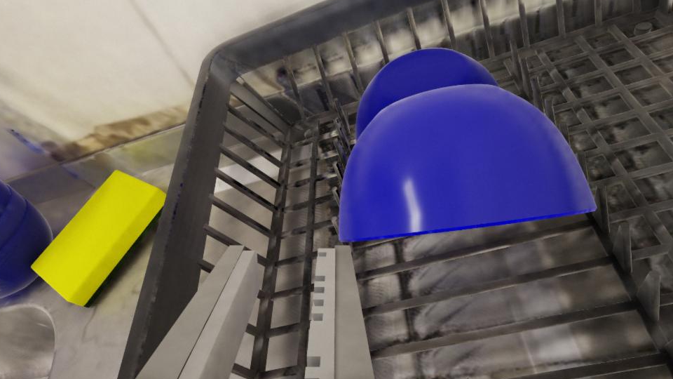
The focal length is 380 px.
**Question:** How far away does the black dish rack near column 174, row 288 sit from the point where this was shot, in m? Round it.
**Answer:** 0.18 metres

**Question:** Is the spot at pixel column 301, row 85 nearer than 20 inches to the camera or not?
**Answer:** yep

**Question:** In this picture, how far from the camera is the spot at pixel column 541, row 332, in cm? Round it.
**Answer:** 20 centimetres

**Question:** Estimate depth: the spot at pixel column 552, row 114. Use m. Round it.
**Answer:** 0.22 metres

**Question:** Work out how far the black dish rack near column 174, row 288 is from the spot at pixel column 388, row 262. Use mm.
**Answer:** 136 millimetres

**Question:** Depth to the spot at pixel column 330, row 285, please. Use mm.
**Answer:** 72 millimetres

